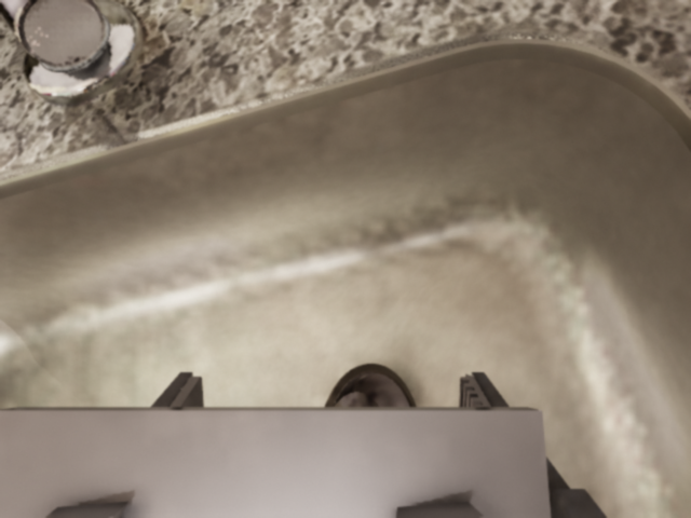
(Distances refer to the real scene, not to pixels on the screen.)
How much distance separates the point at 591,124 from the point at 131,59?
0.17 metres

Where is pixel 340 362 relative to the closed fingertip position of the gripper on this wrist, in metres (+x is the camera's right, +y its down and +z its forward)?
(0.001, 0.015, 0.113)

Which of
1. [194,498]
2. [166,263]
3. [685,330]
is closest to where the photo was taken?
[194,498]

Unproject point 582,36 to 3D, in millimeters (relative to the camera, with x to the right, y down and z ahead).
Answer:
(75, -71, 154)

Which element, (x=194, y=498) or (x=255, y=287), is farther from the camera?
(x=255, y=287)

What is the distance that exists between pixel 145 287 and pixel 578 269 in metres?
0.23

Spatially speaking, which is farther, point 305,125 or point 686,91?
point 305,125

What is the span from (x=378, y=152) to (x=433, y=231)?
71mm

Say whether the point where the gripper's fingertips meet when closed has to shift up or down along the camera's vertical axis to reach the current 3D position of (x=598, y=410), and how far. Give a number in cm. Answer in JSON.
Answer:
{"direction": "down", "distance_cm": 2.9}

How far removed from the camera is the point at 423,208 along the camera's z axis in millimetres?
255

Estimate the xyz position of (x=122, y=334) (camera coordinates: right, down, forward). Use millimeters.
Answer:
(-127, 43, 277)

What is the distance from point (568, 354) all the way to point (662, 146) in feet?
0.36

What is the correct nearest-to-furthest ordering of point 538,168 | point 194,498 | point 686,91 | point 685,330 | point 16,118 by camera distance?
point 194,498 < point 686,91 < point 685,330 < point 16,118 < point 538,168

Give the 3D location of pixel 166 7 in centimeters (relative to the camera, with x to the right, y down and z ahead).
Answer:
(-7.2, -10.1, 19.5)

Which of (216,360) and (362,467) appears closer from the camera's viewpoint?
(362,467)

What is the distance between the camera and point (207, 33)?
18.5cm

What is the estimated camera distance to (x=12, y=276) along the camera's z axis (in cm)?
24.2

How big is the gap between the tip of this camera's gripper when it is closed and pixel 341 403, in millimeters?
77

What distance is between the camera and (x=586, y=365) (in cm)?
22.3

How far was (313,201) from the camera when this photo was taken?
233 millimetres

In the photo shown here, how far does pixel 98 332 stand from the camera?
27.9cm

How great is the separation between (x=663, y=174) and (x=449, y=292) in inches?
4.62

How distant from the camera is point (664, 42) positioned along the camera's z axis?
0.486 feet

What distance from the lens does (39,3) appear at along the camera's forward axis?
123mm

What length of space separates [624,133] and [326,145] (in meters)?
0.11

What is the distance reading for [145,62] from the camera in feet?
0.61

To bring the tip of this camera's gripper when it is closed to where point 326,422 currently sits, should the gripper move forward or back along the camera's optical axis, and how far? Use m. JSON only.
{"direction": "back", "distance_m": 0.117}
